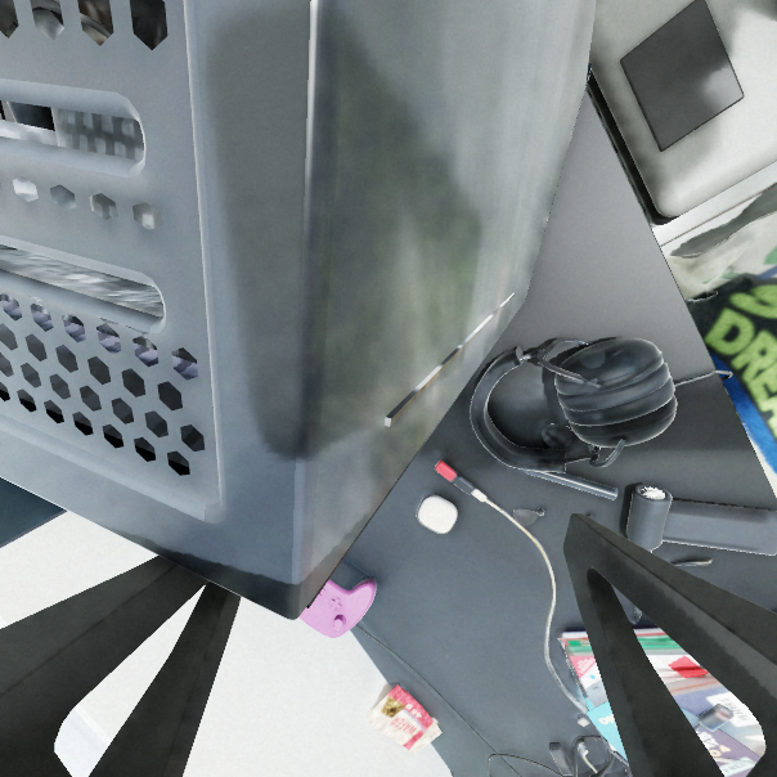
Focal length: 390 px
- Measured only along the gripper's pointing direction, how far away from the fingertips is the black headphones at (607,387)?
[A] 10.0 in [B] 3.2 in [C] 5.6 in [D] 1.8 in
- [A]
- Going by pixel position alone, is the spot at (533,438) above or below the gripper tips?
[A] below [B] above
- [B]
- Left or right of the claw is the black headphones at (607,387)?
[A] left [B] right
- [B]
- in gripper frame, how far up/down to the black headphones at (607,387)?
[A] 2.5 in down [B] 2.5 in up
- [A]
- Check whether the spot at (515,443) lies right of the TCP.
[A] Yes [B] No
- [A]
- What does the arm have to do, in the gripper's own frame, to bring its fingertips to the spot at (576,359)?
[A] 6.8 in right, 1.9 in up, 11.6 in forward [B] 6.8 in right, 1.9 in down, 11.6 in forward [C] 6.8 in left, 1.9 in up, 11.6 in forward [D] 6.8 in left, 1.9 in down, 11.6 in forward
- [B]
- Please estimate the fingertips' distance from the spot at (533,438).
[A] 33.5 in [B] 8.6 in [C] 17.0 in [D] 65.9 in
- [C]
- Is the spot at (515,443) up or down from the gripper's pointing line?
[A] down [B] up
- [A]
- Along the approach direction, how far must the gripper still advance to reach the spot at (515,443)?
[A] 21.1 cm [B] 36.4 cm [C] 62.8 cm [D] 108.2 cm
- [B]
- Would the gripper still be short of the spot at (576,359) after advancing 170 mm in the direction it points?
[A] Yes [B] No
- [A]
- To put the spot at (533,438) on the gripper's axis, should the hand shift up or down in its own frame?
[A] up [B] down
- [B]
